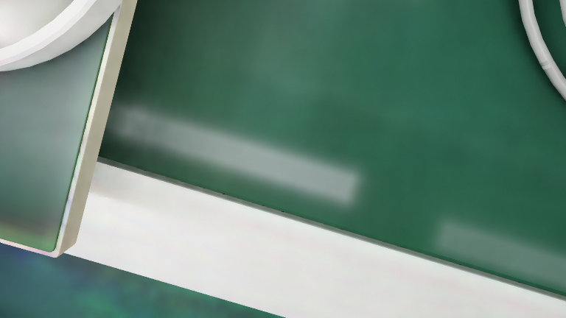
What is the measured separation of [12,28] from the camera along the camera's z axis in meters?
0.14

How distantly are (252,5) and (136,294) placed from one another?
0.12 m

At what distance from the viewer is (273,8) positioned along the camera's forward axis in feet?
0.69

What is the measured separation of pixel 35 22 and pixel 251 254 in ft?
0.38

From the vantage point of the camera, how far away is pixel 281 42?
21.1 cm

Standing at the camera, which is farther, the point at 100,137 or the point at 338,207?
the point at 338,207

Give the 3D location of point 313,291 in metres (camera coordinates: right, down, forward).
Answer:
(0.012, 0.053, 0.218)

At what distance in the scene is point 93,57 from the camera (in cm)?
14.8

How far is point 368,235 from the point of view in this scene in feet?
0.72

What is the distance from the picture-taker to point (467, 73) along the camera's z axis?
0.696ft

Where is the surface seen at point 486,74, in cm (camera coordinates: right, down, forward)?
(7.9, -3.3, 21.2)

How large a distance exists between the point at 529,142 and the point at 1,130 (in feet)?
0.61

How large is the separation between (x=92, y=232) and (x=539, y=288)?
181 millimetres

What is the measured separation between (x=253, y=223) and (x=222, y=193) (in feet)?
0.06

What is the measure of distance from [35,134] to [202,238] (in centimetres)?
8.3

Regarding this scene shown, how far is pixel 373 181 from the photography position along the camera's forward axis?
218 mm

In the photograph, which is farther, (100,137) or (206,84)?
(206,84)

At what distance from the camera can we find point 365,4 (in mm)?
209

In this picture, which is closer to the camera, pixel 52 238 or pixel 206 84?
pixel 52 238

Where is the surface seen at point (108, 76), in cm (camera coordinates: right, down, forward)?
(-4.9, -2.3, 15.5)

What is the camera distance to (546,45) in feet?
0.69
